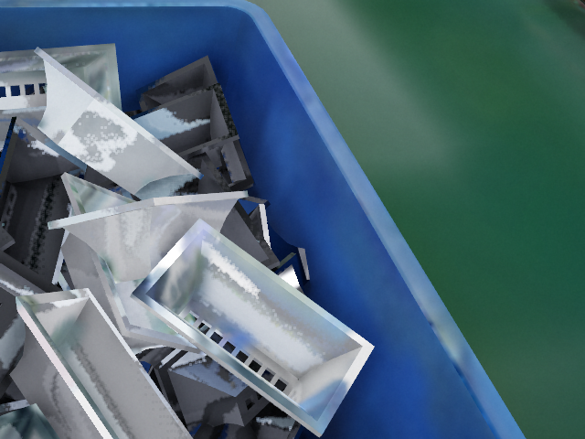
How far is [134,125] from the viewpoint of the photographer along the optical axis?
28.2 cm

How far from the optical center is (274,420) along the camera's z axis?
0.284 meters

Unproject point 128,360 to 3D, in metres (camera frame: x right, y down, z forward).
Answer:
(-0.045, 0.038, 0.243)

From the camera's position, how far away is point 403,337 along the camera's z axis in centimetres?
26.2

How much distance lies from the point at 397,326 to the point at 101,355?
0.086 meters

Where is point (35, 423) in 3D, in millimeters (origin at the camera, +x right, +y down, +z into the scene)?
(-62, 49, 214)

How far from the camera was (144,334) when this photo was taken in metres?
0.246

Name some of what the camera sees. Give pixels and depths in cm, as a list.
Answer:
- reflector (120, 143): 29.1 cm

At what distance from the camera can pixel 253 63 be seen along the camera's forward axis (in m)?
0.366

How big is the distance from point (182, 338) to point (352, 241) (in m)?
0.066

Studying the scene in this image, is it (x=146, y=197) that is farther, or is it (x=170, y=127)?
(x=170, y=127)

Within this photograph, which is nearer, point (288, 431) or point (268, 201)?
point (288, 431)

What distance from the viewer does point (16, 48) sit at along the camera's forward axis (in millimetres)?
353

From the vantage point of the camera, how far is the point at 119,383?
0.788 ft

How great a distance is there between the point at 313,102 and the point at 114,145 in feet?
0.252

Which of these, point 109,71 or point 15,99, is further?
point 109,71

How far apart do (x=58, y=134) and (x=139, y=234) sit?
55 mm

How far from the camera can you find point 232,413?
0.266 m
